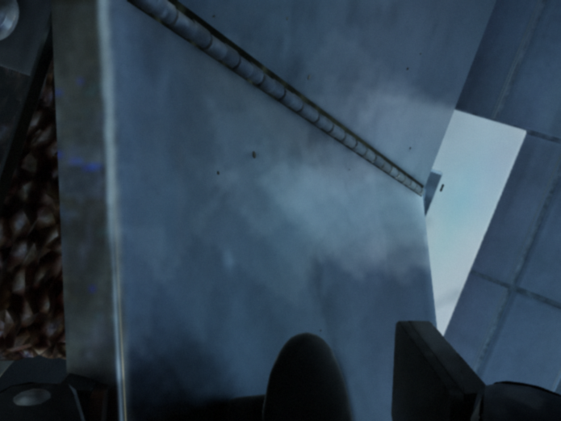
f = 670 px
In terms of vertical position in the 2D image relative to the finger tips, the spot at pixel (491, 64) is further up.
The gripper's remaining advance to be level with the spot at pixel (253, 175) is 1.7 cm.
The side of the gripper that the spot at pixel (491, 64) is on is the right.
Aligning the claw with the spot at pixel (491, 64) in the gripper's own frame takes 15.6 cm to the right and 9.2 cm up.
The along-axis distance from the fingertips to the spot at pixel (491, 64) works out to 32.8 cm.
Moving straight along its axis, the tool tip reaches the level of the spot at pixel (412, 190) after 18.9 cm.
